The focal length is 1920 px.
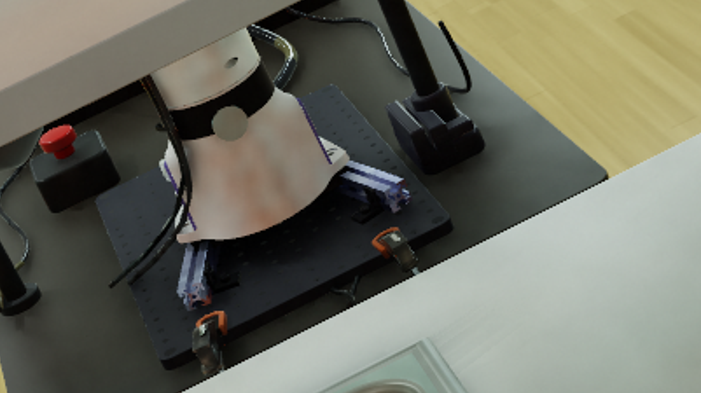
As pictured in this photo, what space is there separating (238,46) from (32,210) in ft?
1.796

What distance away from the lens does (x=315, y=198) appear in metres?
1.861

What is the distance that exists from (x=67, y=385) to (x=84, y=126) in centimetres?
66.5

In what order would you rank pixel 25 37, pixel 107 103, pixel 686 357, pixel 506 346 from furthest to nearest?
pixel 107 103 > pixel 506 346 > pixel 686 357 > pixel 25 37

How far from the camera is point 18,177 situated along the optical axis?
7.789ft

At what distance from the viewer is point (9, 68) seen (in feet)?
3.116

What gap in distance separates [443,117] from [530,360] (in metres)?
0.491

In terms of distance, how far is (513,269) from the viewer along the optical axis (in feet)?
5.405

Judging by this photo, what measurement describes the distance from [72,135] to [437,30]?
44.3 cm

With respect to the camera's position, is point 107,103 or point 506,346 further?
point 107,103

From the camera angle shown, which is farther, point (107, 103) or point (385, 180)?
point (107, 103)

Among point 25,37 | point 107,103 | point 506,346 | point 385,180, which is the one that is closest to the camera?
point 25,37

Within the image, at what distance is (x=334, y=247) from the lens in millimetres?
1844

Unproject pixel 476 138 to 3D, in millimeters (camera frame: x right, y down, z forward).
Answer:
(126, -58, 1923)

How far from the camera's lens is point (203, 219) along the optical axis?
73.55 inches

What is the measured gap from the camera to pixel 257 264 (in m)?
1.875

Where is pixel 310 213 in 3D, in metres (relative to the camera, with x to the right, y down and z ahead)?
(-0.040, 0.018, 1.930)

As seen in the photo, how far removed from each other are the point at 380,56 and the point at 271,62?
181 millimetres

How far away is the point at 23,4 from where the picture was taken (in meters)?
1.023

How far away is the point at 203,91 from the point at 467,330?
1.245 ft

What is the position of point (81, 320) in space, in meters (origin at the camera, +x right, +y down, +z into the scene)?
(-0.272, 0.126, 1.949)

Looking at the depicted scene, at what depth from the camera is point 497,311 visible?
1.595 metres
